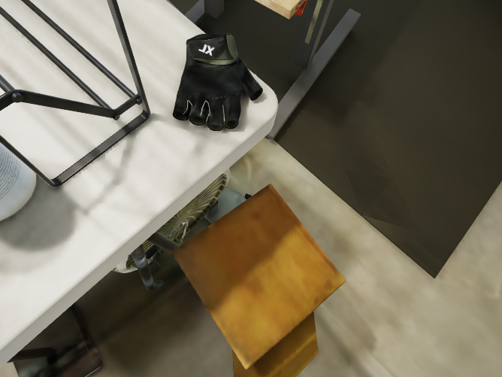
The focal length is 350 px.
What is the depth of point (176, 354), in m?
1.186
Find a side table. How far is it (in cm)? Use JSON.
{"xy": [252, 248], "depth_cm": 80.8}
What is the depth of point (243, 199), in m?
1.367
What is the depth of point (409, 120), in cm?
166.5
